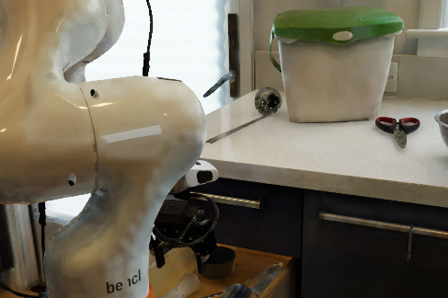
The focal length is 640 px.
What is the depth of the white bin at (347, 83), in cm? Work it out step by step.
Physical span ≈ 27.5 cm
Edge pixels: (273, 64), (389, 64)
Span in the image = 389 − 273 = 116 px
Depth = focal length × physical span ÷ span in the image = 640 × 27.5 ÷ 116 = 151.7 cm
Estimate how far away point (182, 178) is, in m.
1.125
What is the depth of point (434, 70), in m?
1.576
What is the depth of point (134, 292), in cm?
66.2
